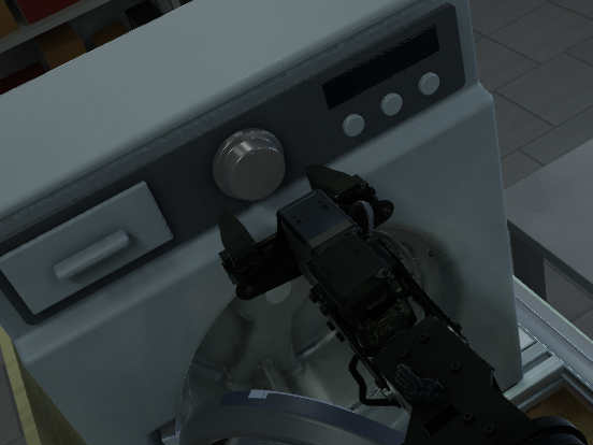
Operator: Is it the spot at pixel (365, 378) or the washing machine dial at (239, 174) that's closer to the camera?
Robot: washing machine dial at (239, 174)
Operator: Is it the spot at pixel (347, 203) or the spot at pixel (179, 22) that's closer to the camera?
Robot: spot at pixel (347, 203)
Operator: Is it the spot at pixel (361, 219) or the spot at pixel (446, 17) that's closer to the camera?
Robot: spot at pixel (361, 219)
